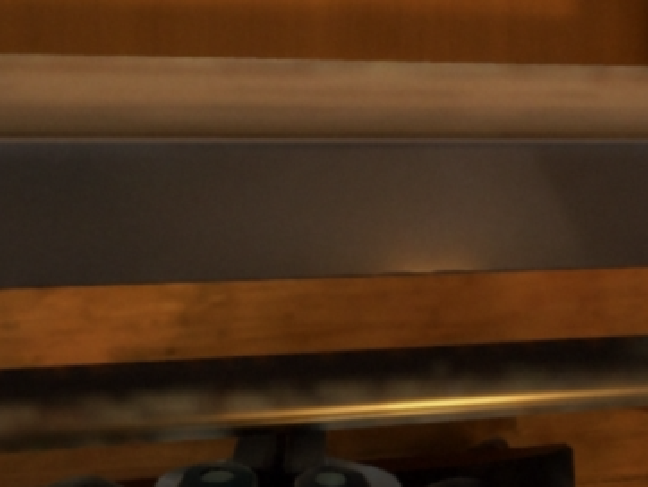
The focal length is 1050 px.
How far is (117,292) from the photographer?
1012 mm

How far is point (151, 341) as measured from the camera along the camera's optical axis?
1026 millimetres

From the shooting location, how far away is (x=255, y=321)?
104.9 centimetres

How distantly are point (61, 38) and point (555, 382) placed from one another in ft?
0.456

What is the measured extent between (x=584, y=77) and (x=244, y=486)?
91 millimetres

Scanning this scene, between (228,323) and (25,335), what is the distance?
19.2cm

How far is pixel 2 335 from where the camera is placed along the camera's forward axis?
991 mm

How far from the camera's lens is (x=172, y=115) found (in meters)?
0.166

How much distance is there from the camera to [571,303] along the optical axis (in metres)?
1.135

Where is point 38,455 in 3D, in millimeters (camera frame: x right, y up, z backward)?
(-273, -203, -1013)

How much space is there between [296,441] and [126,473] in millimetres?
894

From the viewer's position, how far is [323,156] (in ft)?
0.476

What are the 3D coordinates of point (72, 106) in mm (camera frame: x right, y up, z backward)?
(-39, 21, -162)

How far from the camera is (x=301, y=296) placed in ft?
3.472

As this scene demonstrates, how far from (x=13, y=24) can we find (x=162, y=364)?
0.105 metres

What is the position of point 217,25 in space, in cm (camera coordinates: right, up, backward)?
(-2.6, 5.3, -25.6)

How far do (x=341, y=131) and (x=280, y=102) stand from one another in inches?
0.44

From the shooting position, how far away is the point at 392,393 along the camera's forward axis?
0.610 feet
